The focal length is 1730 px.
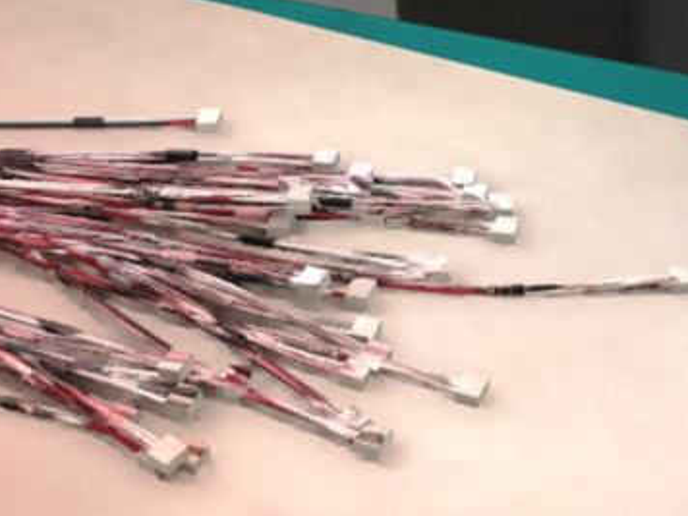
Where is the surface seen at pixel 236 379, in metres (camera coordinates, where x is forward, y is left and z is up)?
(0.407, 0.025, -0.029)

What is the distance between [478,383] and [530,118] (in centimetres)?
11.3

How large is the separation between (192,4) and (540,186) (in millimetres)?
150

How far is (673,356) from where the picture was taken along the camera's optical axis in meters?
0.407

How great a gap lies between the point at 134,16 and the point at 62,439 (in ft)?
0.622

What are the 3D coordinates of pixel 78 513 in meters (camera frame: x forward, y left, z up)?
(0.387, 0.059, -0.057)

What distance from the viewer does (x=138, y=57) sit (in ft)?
1.752

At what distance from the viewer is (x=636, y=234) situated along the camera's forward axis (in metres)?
0.443

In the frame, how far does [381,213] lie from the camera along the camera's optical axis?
0.453m

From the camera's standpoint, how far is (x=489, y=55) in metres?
0.521

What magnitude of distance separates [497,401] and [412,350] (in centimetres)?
2.7

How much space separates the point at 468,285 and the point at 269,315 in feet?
0.164

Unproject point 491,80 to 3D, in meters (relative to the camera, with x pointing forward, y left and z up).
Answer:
(0.505, -0.043, 0.052)

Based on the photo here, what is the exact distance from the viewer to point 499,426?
39.5cm

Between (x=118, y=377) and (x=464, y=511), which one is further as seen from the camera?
(x=118, y=377)

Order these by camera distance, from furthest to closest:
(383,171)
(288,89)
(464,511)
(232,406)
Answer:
(288,89), (383,171), (232,406), (464,511)

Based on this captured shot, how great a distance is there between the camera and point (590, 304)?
42.4 centimetres

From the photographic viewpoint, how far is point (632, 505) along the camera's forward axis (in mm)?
372

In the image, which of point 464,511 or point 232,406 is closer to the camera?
point 464,511

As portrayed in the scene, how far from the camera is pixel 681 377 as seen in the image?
0.401 metres

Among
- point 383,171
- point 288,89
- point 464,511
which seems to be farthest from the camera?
point 288,89

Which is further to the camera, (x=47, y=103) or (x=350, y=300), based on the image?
(x=47, y=103)

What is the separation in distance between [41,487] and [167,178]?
107mm
